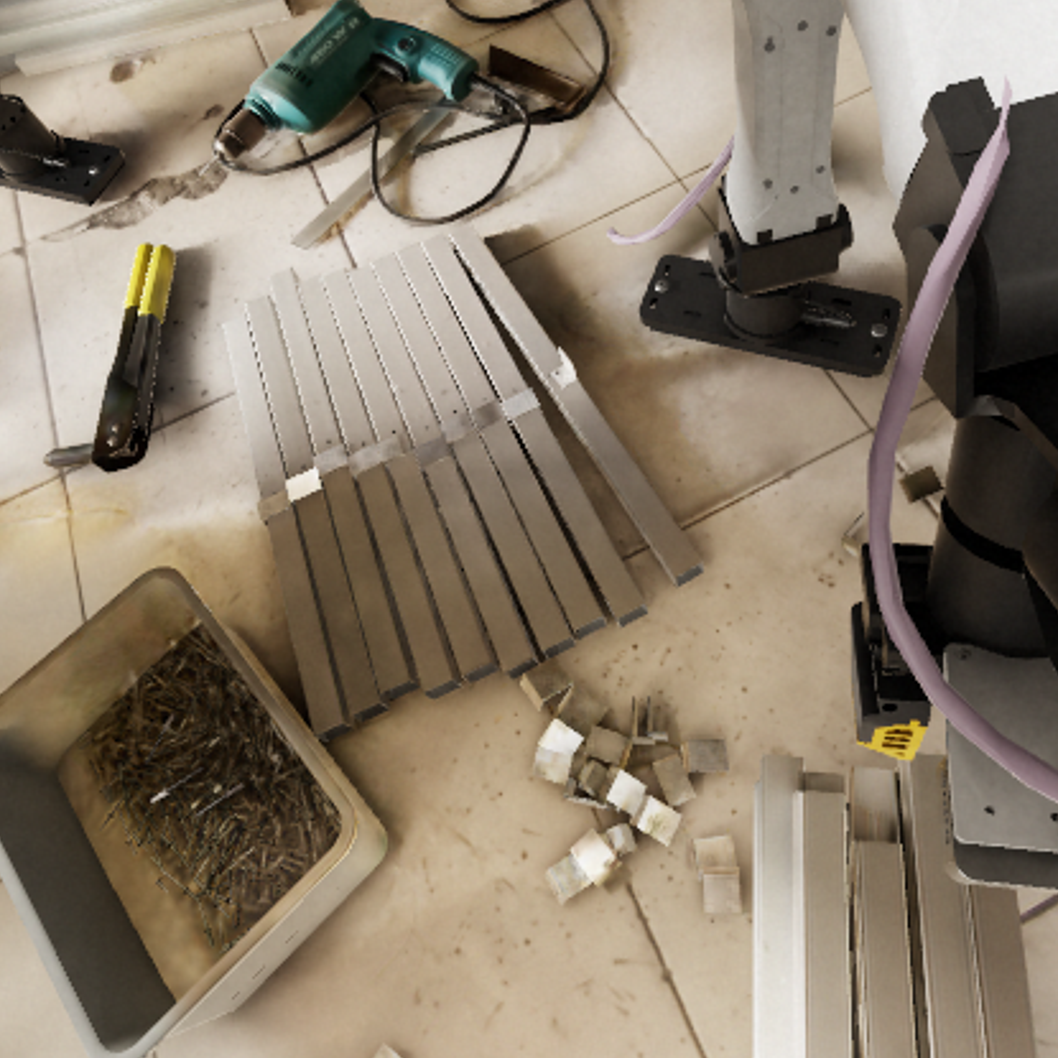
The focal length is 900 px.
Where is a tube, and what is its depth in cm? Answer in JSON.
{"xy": [824, 1018], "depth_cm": 41.2}
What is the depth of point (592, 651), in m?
0.627
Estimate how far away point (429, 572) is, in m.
0.650
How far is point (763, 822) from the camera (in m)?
0.477
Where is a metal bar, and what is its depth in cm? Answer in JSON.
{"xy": [432, 539], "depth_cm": 66.3}
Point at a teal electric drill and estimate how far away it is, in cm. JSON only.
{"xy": [307, 67], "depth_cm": 89.5}
